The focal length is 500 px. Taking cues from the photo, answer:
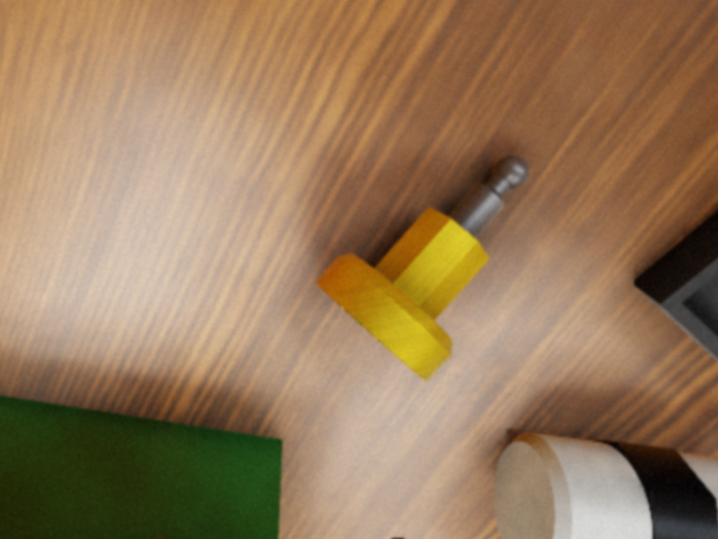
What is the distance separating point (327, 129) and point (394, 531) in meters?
0.155

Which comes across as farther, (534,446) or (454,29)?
(534,446)

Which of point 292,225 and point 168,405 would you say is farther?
point 168,405

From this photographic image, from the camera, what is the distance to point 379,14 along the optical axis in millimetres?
122

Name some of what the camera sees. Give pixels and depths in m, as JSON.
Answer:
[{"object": "yellow stepped knob", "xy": [394, 308], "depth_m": 0.116}]

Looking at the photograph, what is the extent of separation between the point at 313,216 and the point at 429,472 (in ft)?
0.349

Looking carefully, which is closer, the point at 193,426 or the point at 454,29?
the point at 454,29

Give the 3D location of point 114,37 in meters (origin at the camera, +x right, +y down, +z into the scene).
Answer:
(-0.060, -0.057, 0.116)

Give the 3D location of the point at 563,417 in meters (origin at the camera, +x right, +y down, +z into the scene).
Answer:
(0.068, 0.050, 0.182)

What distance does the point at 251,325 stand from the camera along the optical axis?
0.505 feet

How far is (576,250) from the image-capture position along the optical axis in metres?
0.155

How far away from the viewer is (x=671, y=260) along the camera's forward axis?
15.3cm

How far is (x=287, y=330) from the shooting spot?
0.156 metres

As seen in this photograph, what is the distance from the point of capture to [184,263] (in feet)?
0.468

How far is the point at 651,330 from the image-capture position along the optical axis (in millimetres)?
170

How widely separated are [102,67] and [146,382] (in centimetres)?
9.7

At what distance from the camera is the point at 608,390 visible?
0.586ft

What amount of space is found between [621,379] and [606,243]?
0.051 meters
